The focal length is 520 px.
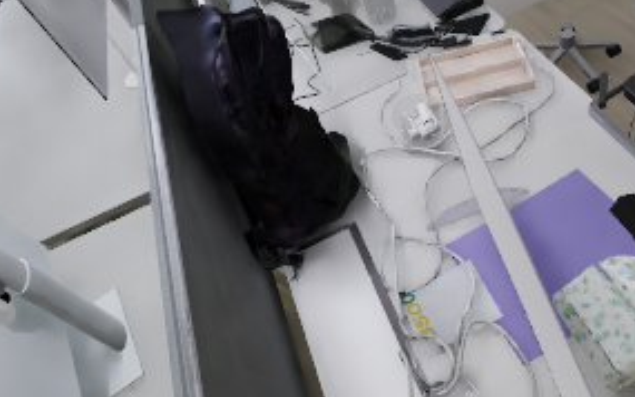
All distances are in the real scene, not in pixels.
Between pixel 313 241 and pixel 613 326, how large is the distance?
600 mm

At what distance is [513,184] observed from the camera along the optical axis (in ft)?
3.387

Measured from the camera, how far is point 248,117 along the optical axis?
2.802 feet

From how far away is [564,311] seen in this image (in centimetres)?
76.0

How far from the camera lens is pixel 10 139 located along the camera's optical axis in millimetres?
1723

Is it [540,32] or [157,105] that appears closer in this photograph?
[157,105]

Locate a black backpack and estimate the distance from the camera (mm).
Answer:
[255, 126], 871 mm

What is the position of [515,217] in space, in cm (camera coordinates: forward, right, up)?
(98.5, 38.7, -3.6)

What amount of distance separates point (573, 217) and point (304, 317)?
544 millimetres

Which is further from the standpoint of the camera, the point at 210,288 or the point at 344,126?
the point at 344,126

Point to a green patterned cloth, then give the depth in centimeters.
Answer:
(629, 331), 66.0 centimeters

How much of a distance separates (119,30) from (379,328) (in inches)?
60.85

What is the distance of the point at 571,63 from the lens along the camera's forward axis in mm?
2110

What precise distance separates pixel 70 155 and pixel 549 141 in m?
1.298

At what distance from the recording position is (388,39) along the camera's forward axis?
4.539 feet

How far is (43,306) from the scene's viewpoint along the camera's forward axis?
944 mm

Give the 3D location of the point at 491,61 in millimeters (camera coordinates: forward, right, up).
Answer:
(1254, 437, 344)

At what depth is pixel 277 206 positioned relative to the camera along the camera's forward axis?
96.8cm

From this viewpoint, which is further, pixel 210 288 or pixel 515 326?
pixel 515 326
